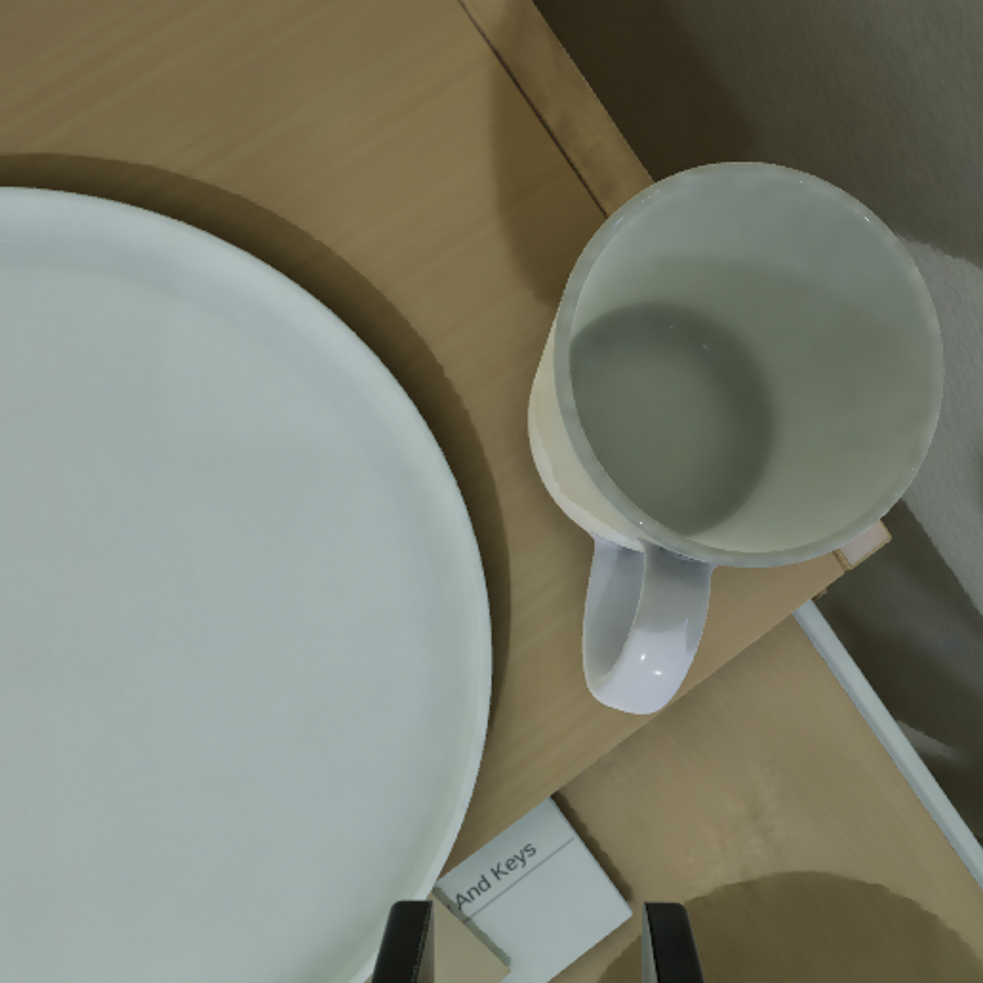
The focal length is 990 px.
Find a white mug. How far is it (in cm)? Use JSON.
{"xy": [751, 380], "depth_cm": 31.1}
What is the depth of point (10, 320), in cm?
28.5
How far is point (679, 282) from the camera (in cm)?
28.7
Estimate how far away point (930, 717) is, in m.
0.673
